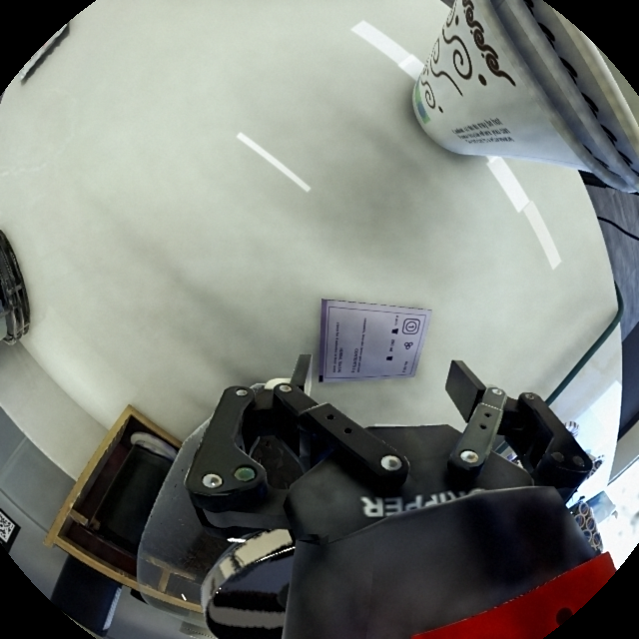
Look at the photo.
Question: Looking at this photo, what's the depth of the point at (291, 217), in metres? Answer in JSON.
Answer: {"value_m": 0.153}

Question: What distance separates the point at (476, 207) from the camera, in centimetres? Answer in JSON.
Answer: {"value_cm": 14.0}

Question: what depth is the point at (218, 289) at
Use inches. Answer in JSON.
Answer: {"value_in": 7.0}

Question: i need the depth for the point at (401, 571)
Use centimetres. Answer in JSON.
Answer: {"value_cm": 2.6}

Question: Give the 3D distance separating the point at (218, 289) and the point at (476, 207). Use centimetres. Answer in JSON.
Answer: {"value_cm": 18.2}

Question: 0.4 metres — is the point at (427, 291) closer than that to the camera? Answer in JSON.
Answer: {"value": true}

